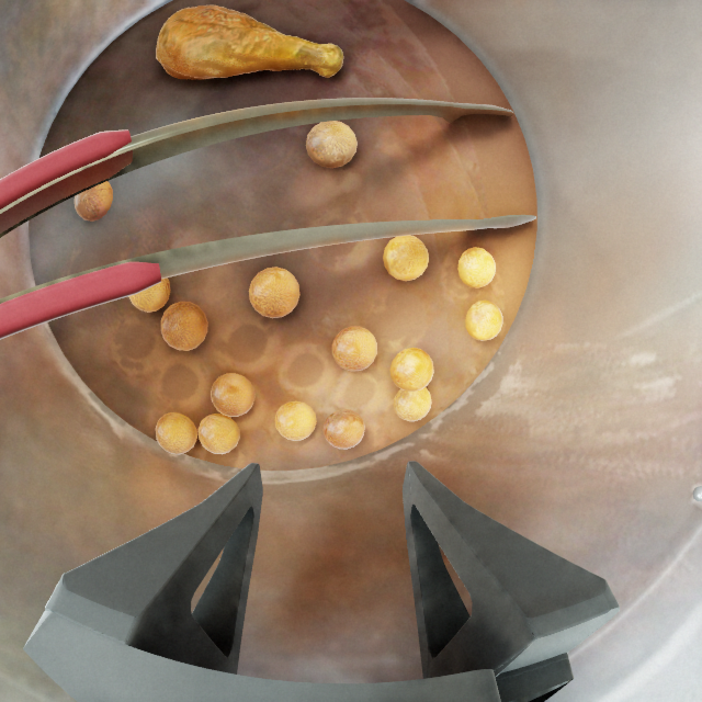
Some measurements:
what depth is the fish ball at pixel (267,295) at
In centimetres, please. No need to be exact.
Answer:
Approximately 17 cm.
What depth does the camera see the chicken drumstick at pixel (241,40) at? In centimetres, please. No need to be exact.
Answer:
I'd estimate 12 cm.
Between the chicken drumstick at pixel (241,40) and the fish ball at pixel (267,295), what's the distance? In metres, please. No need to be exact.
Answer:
Close to 0.14 m.
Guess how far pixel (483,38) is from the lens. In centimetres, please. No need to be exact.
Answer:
14 cm or so.
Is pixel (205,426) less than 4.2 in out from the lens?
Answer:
No.
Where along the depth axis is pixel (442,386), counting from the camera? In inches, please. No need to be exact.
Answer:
Pixel (442,386) sits about 9 in away.
